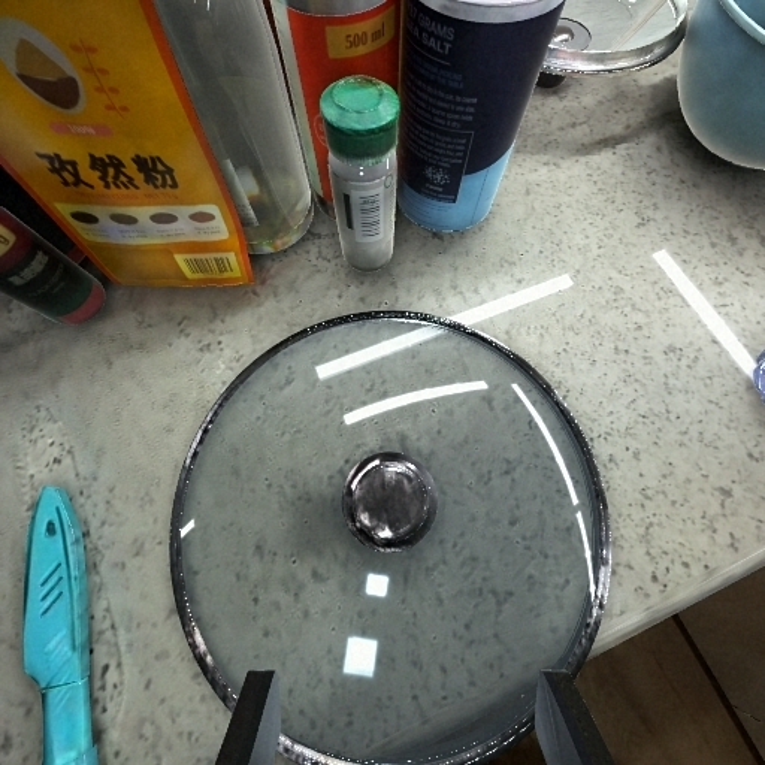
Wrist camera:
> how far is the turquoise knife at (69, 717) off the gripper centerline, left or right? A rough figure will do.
Left: 17 cm
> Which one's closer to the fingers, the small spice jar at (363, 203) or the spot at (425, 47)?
The small spice jar at (363, 203)
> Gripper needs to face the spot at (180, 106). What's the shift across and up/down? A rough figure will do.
Left: 10 cm and up: 20 cm
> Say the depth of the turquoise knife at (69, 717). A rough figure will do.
17 cm
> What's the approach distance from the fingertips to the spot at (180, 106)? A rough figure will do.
10 cm
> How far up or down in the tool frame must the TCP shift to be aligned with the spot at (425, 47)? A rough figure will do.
Up: 24 cm
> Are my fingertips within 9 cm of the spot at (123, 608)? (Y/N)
N
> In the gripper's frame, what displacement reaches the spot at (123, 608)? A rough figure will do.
Left: 16 cm, down: 6 cm and forward: 9 cm
